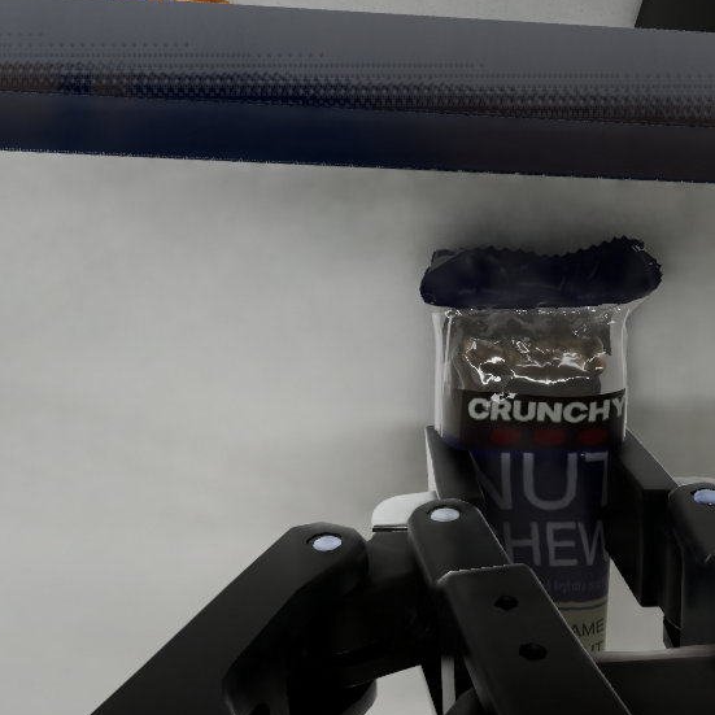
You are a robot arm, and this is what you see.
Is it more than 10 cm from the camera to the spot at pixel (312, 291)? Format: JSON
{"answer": true}
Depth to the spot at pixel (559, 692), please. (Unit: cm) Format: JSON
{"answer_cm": 7.9}
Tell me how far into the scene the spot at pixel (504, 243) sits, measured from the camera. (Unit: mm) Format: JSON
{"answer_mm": 149}
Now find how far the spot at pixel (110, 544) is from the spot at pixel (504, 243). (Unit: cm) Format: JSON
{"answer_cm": 13.3}
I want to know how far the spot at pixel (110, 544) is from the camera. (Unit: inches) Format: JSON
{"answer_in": 8.4}
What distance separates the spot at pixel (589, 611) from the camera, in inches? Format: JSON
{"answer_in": 6.3}
